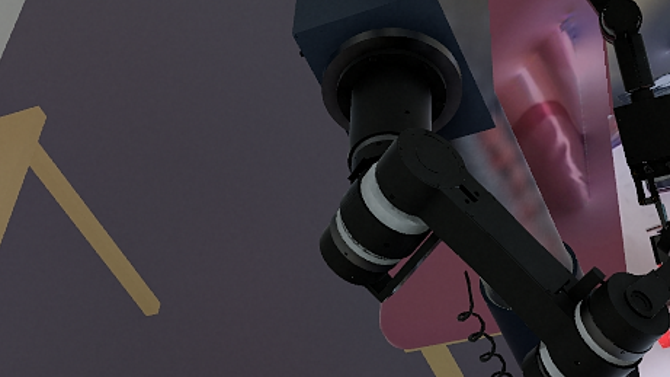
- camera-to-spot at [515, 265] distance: 130 cm
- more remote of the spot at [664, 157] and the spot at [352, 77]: the spot at [664, 157]
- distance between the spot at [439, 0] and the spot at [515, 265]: 36 cm
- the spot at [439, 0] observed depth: 150 cm
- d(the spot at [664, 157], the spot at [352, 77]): 70 cm
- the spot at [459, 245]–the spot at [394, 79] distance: 25 cm
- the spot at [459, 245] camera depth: 133 cm
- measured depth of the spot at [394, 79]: 149 cm
